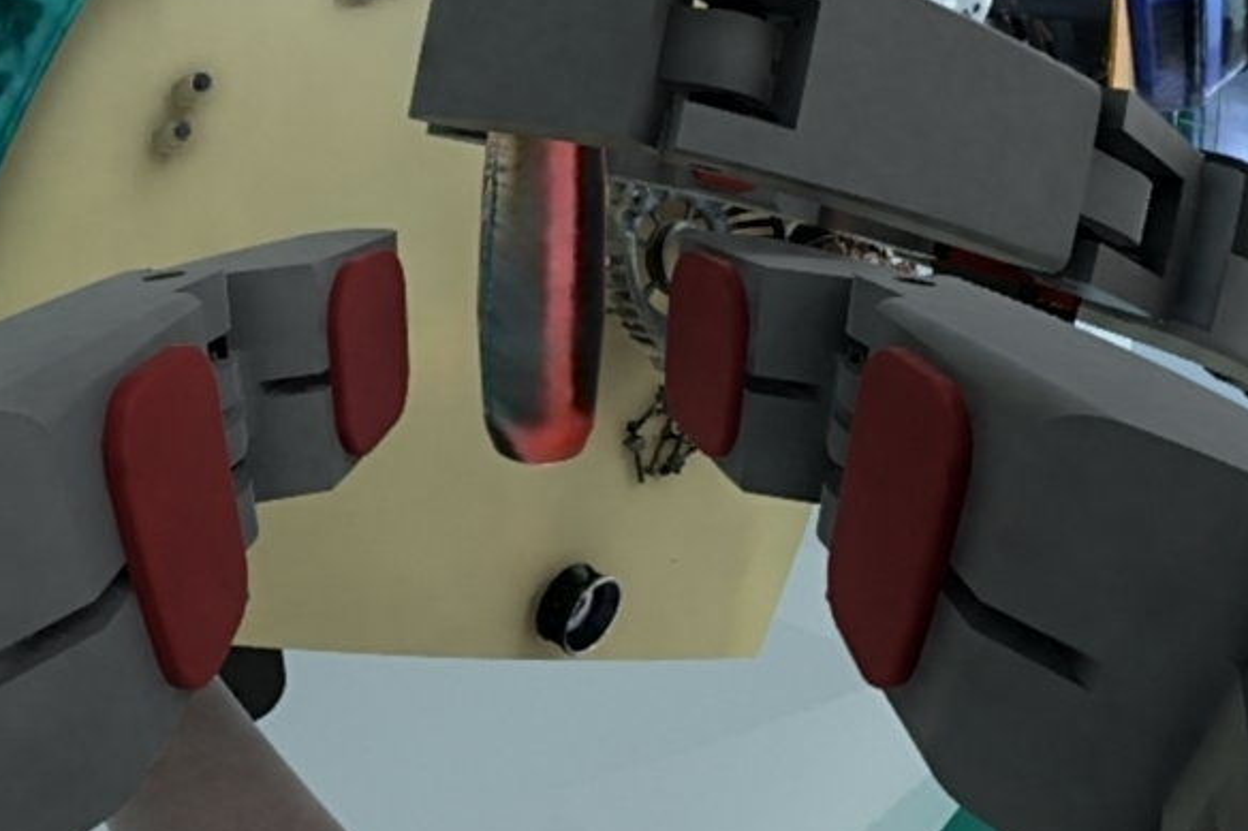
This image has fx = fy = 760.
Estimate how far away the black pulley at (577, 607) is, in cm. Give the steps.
Actual span ≈ 5.4 cm
Edge pixels: (558, 644), (597, 572)
Apparent span = √((597 - 558)² + (644 - 572)²) = 82 px
Depth = focal length · actual span / apparent span = 760 · 5.4 / 82 = 50.0 cm
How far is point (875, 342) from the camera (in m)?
0.073
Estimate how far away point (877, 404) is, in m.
0.068
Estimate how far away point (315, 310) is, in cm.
9.8
